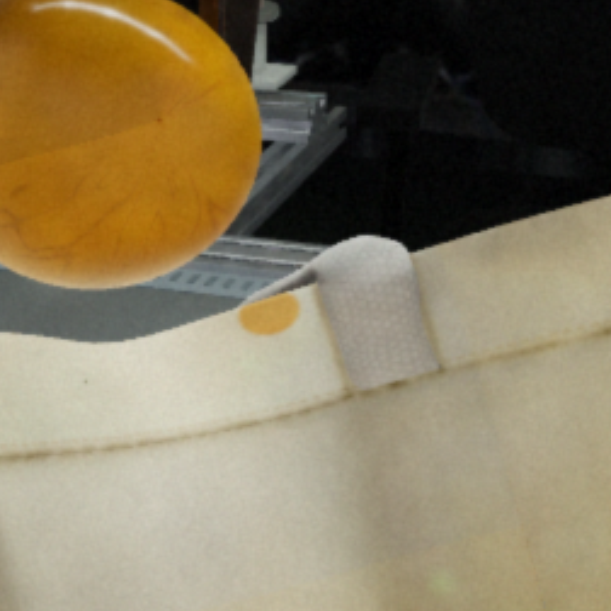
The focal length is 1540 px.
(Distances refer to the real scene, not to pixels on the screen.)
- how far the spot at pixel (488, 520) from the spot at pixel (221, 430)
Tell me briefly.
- About 6.8 cm, straight-line.
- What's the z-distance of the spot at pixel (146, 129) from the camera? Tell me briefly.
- Estimated at 22.6 cm.
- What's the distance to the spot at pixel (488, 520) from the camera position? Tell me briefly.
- Around 37.2 cm.
